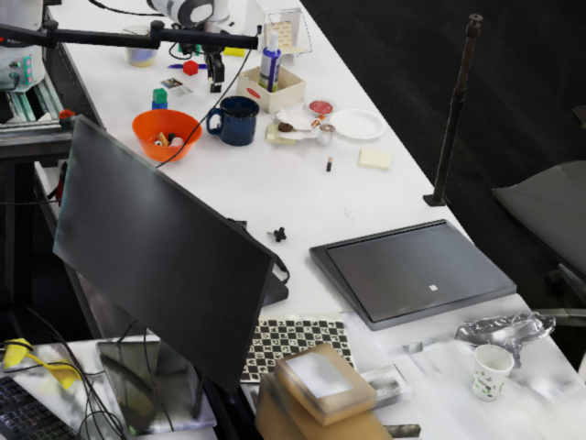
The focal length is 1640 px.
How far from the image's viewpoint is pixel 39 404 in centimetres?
330.0

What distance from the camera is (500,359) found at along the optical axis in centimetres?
352.1

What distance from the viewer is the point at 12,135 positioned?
153.19 inches

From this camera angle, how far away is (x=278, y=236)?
388.6 cm

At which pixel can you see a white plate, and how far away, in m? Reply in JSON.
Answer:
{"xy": [346, 121], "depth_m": 4.386}

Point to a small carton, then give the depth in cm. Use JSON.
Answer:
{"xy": [312, 371], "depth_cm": 325.6}

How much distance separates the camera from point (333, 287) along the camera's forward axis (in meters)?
3.781

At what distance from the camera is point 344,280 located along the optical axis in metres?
3.763

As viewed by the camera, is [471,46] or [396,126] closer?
[471,46]

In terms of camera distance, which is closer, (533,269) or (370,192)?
(370,192)

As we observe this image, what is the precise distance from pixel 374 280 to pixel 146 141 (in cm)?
70.2

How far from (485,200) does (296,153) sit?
59.46 inches

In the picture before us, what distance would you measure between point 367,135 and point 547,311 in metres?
0.925

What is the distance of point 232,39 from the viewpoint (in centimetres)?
361.0

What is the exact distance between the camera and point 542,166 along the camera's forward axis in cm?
581.6

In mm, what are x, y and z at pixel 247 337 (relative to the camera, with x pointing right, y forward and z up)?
(-84, 3059, -219)

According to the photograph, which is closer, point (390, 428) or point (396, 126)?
point (390, 428)

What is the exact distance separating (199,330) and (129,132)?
1.164 meters

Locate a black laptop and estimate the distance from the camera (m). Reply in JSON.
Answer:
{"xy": [432, 269], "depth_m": 3.834}

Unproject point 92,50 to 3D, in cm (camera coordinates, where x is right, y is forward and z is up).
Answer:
(-55.1, 452.7, 46.5)

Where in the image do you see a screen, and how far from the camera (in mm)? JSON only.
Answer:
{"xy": [221, 284], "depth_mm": 3071}

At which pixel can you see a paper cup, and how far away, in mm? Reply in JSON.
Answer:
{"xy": [491, 370], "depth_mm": 3449}
